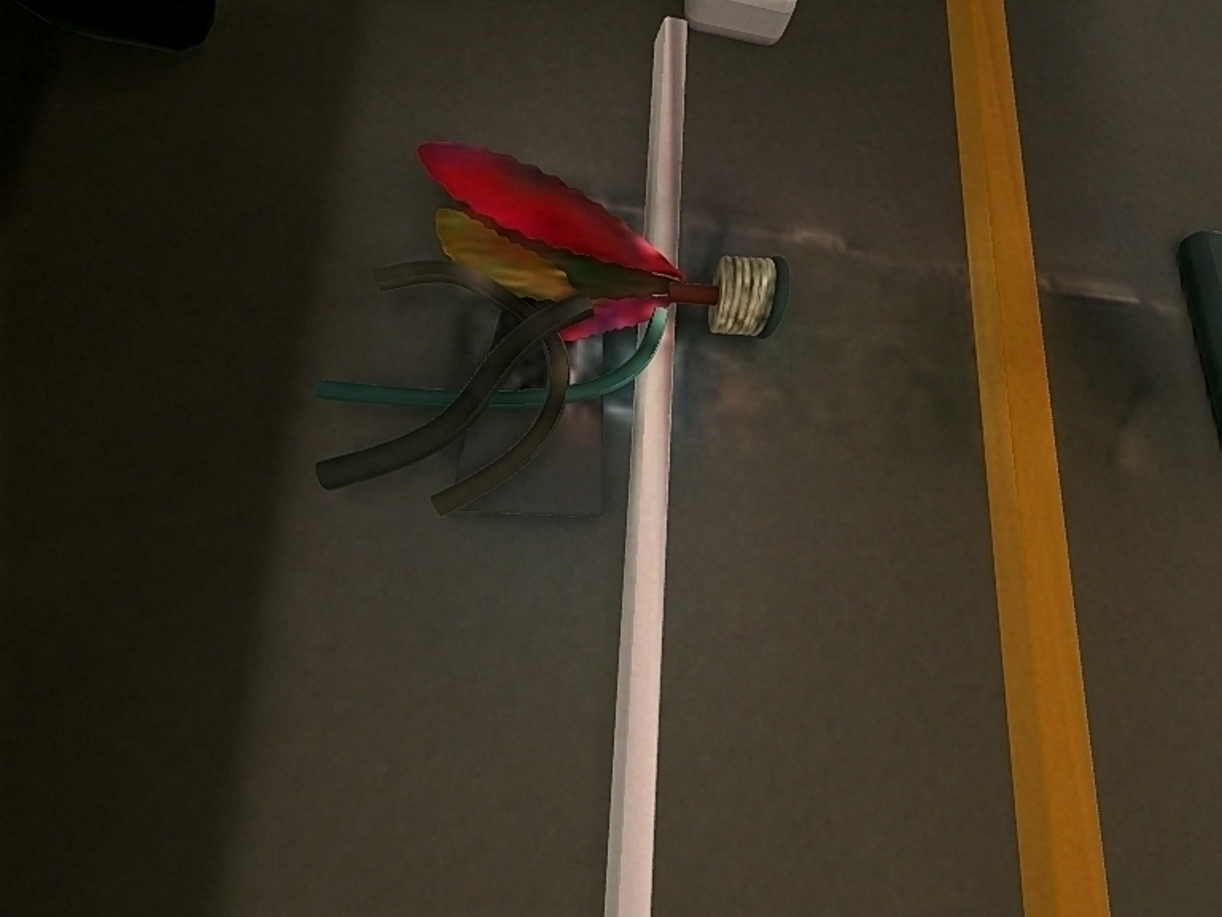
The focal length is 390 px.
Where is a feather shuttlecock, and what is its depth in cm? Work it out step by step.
Position in the image: (602, 253)
Edge pixels: (437, 210), (771, 334)
Span in pixels = √((771 - 437)² + (334 - 210)²) = 356 px
Physical span ≈ 18.3 cm
Distance from the camera = focal length · physical span / span in pixels = 390 · 18.3 / 356 = 20.0 cm
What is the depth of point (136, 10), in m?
0.17
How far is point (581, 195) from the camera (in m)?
0.20
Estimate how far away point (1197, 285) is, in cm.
29.5
